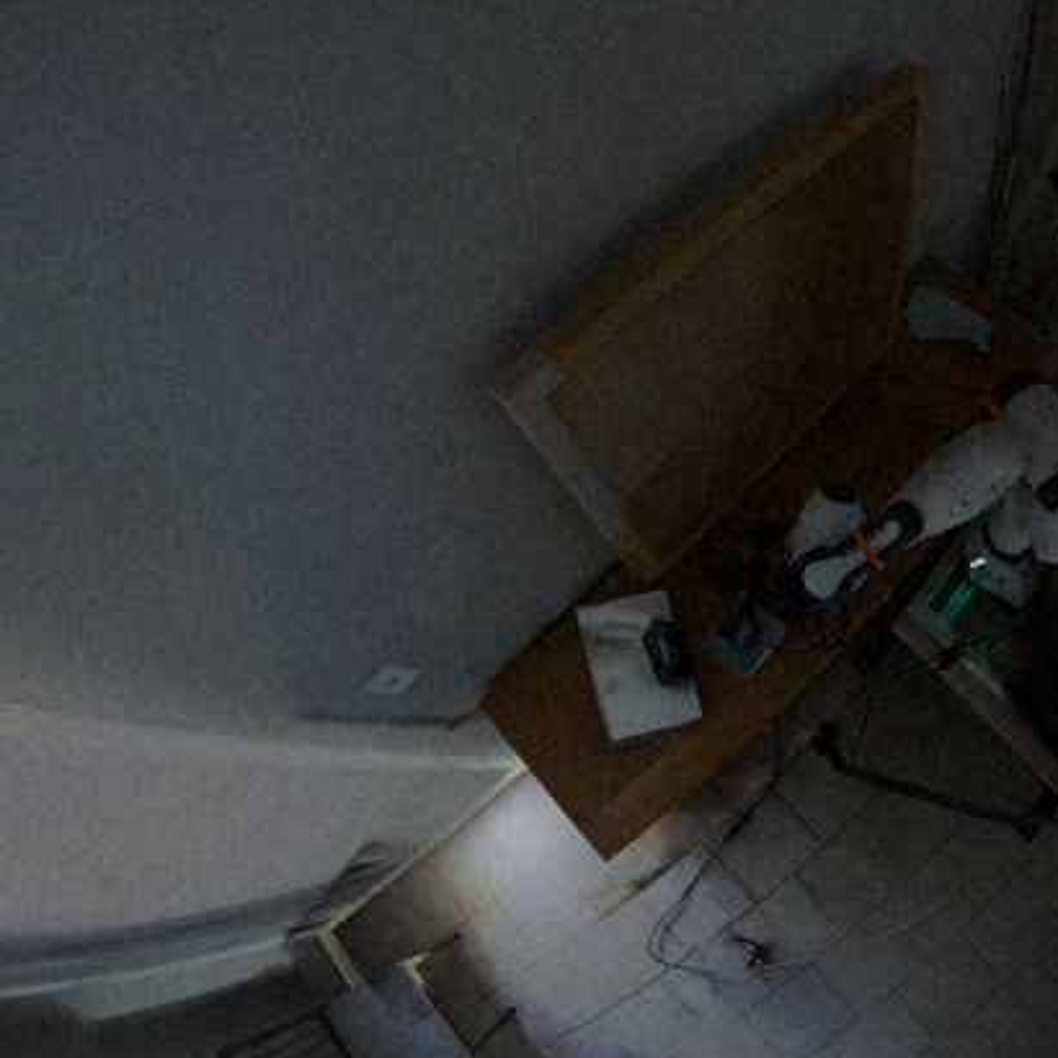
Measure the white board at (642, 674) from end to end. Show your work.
True size ~ 31.4 cm
Edge pixels: (625, 598), (657, 735)
Apparent size = sqrt((657 - 625)**2 + (735 - 598)**2) = 141 px
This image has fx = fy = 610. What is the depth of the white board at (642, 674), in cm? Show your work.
Depth = focal length * true size / apparent size = 610 * 31.4 / 141 = 135.8 cm
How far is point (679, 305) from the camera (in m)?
0.70
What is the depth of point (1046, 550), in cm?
81.8
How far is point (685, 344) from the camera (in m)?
0.77
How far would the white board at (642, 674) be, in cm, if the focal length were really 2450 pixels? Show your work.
Depth = focal length * true size / apparent size = 2450 * 31.4 / 141 = 545.6 cm
